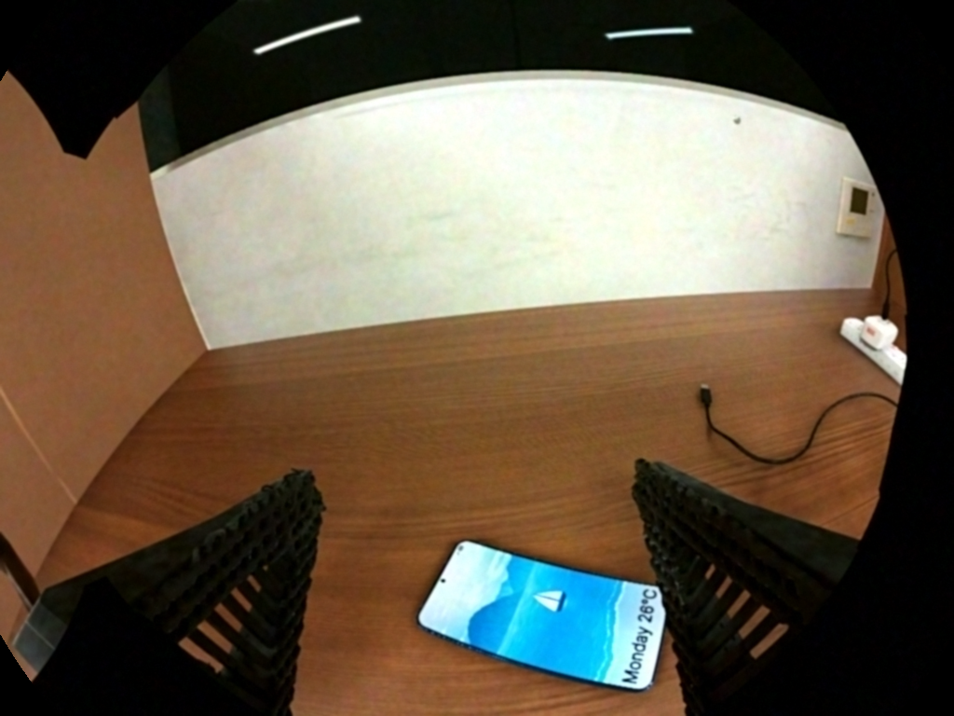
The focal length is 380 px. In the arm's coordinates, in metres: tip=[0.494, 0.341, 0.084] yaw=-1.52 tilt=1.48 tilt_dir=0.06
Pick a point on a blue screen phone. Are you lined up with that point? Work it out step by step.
Blue screen phone: at (503, 626)
Spot straight below the gripper: (506, 651)
Offset right in the image ≈ 0.000 m
Offset up in the image ≈ 0.018 m
Image right, in the arm's axes = (cos(yaw), sin(yaw)) = (cos(-1.52), sin(-1.52)) = (0.051, -0.999)
Image up, in the arm's axes = (-sin(yaw), cos(yaw)) = (0.999, 0.051)
Move = offset right · image right + offset up · image up = 0.000 · (0.051, -0.999) + 0.018 · (0.999, 0.051) = (0.018, 0.001) m
Goal = tip + move = (0.494, 0.341) + (0.018, 0.001) = (0.512, 0.342) m
Distance to move = √(0.018² + 0.001²) = 0.018 m
Lined up (within 0.02 m)? 0.018 < 0.02, so yes
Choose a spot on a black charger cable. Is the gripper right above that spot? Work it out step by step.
Black charger cable: at (720, 433)
Spot straight below the gripper: (506, 651)
Offset right in the image ≈ 0.219 m
Offset up in the image ≈ 0.162 m
Image right, in the arm's axes = (cos(yaw), sin(yaw)) = (cos(-1.52), sin(-1.52)) = (0.051, -0.999)
Image up, in the arm's axes = (-sin(yaw), cos(yaw)) = (0.999, 0.051)
Move = offset right · image right + offset up · image up = 0.219 · (0.051, -0.999) + 0.162 · (0.999, 0.051) = (0.173, -0.211) m
Goal = tip + move = (0.494, 0.341) + (0.173, -0.211) = (0.667, 0.130) m
Distance to move = √(0.173² + (-0.211)²) = 0.273 m
Lined up (within 0.02 m)? 0.273 ≥ 0.02, so no
